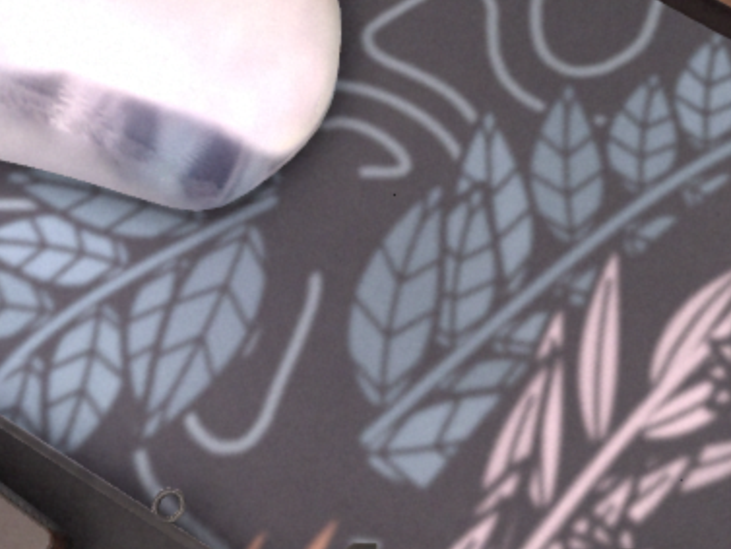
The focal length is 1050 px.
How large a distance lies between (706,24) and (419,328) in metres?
0.081

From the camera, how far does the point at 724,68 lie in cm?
19.4

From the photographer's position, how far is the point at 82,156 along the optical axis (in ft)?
0.619

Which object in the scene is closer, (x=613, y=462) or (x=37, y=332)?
(x=613, y=462)

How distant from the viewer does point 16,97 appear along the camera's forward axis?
0.182 m

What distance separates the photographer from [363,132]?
0.199m

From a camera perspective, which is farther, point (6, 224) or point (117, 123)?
point (6, 224)

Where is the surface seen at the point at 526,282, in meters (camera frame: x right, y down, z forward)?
(0.029, 0.001, 0.185)

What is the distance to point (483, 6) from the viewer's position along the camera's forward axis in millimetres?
205

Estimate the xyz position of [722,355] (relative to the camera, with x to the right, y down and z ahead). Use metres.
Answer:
(0.061, 0.014, 0.176)

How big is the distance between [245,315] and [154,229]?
25mm

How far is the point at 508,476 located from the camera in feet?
0.571

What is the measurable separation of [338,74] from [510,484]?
85mm

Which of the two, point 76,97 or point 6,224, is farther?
point 6,224

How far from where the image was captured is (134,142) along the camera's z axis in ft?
0.597

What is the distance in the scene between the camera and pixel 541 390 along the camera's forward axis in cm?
17.8

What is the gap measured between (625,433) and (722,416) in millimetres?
17

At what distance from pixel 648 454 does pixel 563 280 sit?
0.034m

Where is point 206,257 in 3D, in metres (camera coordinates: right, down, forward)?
(-0.029, -0.003, 0.195)

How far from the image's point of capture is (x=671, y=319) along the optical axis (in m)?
0.179

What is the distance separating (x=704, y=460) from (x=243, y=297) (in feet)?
0.281
